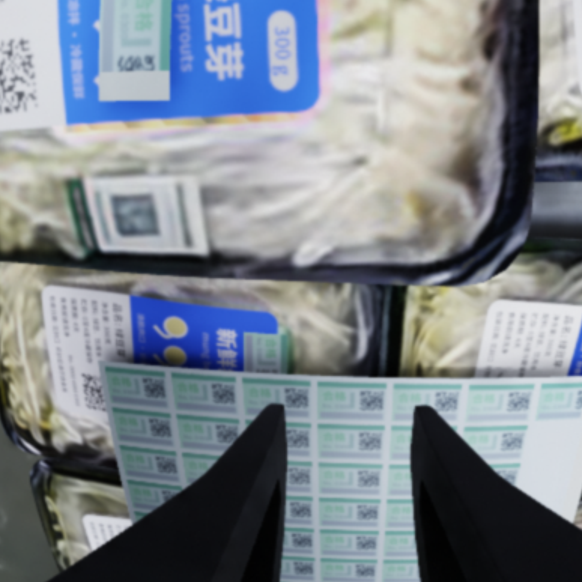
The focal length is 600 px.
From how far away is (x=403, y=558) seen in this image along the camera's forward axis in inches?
9.98

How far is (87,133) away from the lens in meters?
0.13

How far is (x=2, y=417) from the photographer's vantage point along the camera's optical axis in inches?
10.70

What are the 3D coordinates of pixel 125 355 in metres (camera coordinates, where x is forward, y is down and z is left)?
(0.242, 0.027, 0.069)

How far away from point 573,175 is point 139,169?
0.16 m

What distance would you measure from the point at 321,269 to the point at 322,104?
0.135ft

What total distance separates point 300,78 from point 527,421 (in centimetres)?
16.6

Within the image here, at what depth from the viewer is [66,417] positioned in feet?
0.84

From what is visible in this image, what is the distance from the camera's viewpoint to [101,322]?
0.780ft

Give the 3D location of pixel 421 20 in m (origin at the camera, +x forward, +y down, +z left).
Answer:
(0.117, -0.058, -0.027)

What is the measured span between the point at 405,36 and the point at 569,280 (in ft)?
0.46

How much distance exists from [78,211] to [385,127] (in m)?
0.08

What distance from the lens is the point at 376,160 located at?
0.417 ft

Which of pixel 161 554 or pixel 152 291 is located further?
pixel 152 291

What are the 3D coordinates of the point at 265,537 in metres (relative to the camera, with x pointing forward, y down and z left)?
(0.098, 0.043, 0.005)

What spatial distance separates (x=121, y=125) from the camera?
13.0cm

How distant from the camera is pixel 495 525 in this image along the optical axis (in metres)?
0.06

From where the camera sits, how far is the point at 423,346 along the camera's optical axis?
0.23 m

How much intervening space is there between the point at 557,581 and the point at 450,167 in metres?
0.10
